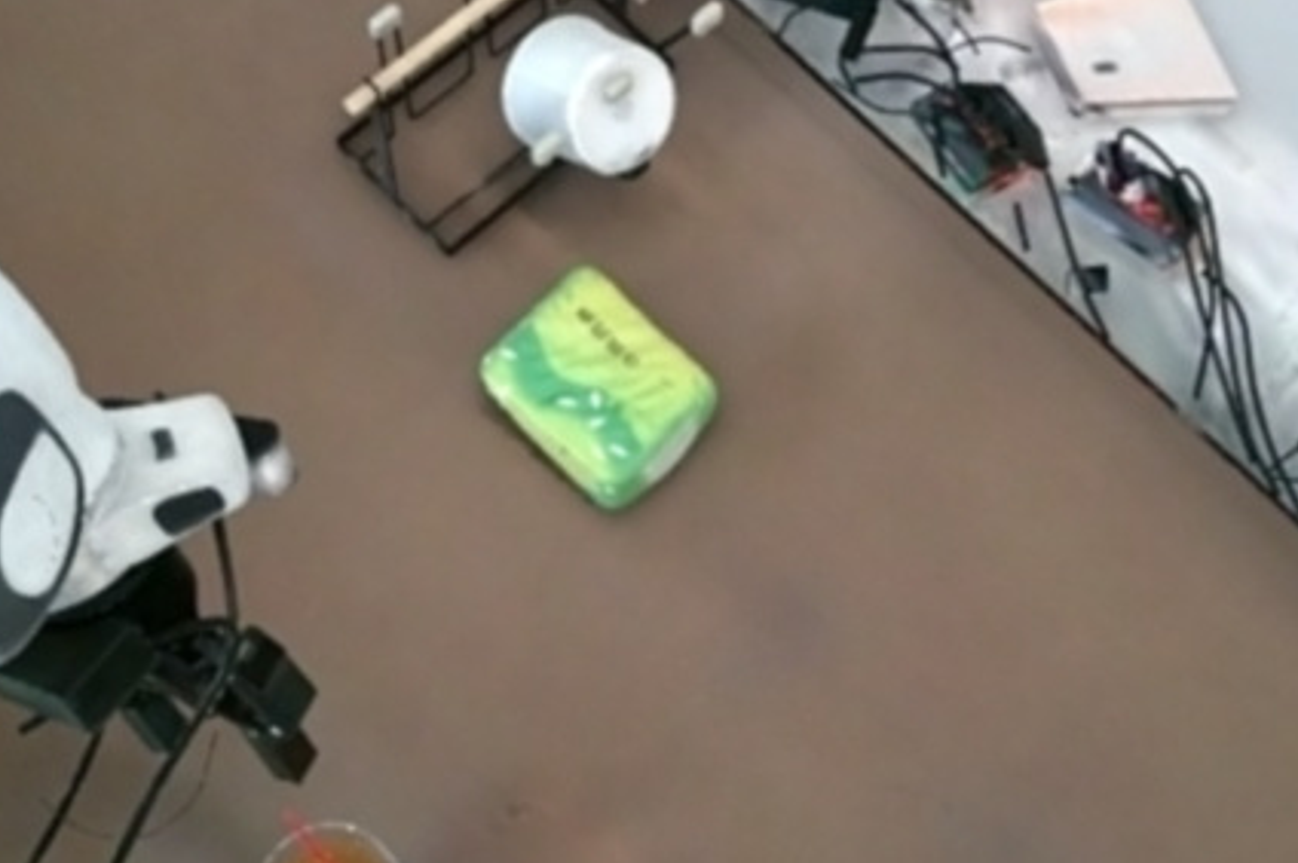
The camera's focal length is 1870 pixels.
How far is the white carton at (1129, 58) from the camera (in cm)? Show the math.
Real size: about 12.9 cm
Edge pixels: (1060, 91), (1202, 25)
Apparent size = sqrt((1202 - 1060)^2 + (91 - 25)^2) = 157 px
Depth = focal length * real size / apparent size = 1870 * 12.9 / 157 = 153.6 cm
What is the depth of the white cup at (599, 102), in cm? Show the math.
Real size: about 11.3 cm
Edge pixels: (511, 58), (663, 134)
Apparent size = sqrt((663 - 511)^2 + (134 - 58)^2) = 170 px
Depth = focal length * real size / apparent size = 1870 * 11.3 / 170 = 124.3 cm
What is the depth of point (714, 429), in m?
1.32
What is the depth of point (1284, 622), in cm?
131.5
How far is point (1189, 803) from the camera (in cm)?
125.3
